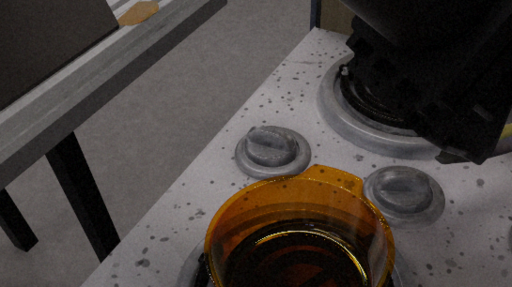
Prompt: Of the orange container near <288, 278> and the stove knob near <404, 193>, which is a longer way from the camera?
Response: stove knob

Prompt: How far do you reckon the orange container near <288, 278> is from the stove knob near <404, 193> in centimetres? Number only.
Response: 10.0

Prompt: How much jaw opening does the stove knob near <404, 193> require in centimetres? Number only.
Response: 3.5

